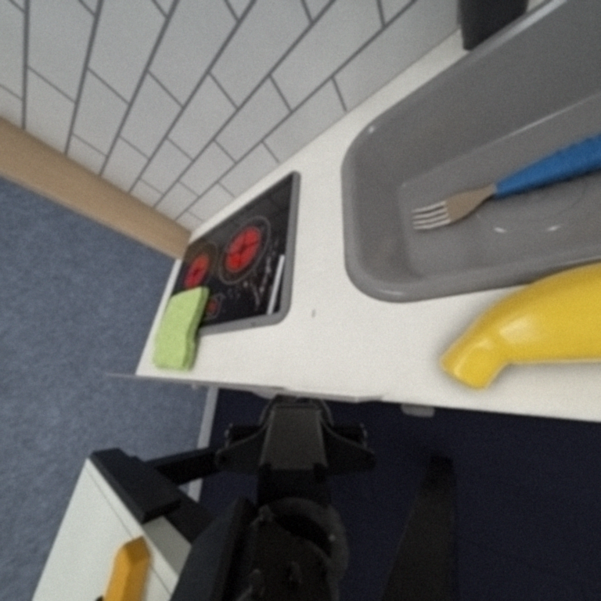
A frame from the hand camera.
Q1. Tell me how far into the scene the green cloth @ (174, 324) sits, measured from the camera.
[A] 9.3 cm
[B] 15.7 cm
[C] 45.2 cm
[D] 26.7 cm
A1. [D]

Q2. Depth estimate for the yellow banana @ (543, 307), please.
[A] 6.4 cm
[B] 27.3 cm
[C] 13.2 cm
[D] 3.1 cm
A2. [A]

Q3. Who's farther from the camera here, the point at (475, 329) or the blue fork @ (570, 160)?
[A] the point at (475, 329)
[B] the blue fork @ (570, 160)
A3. [B]

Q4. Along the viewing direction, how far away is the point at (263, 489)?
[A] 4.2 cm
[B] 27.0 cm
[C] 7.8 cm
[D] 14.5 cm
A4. [C]

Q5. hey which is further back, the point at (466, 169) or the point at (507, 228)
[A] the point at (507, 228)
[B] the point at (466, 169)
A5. [B]

